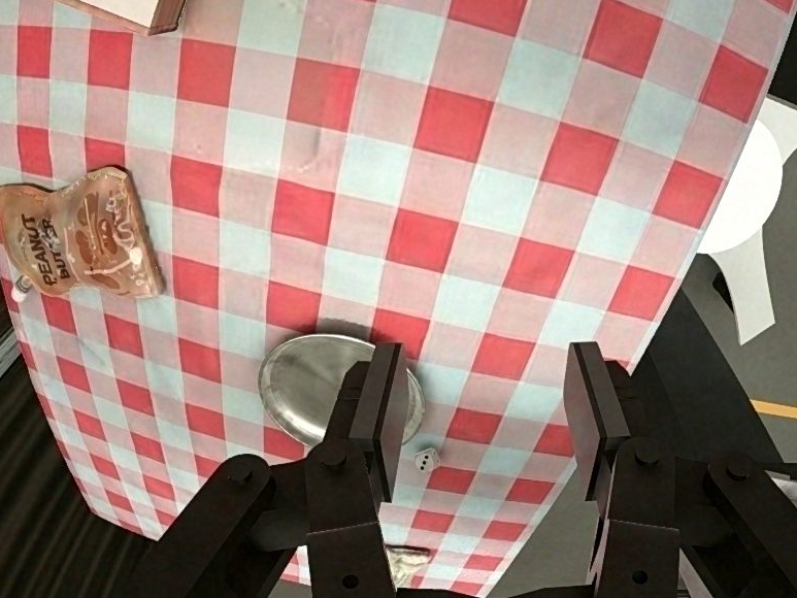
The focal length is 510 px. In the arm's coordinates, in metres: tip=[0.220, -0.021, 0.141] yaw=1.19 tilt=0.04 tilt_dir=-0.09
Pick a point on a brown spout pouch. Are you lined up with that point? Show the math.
Brown spout pouch: pixel (93, 243)
Spot straight below the gripper: (476, 156)
Error right in the picture ~ -0.288 m
Error up in the picture ~ -0.041 m
Picture right, in the arm's axes = (cos(yaw), sin(yaw)) = (cos(1.19), sin(1.19)) = (0.372, 0.928)
Picture up, in the arm's axes = (-sin(yaw), cos(yaw)) = (-0.928, 0.372)
Move = error right * picture right + error up * picture up = -0.288 * (0.372, 0.928) + (-0.041) * (-0.928, 0.372) = (-0.069, -0.283) m
New position = tip + move = (0.220, -0.021) + (-0.069, -0.283) = (0.151, -0.304) m
Distance to move = sqrt((-0.069)**2 + (-0.283)**2) = 0.291 m
Lined up (within 0.02 m)? 0.291 >= 0.02, so no
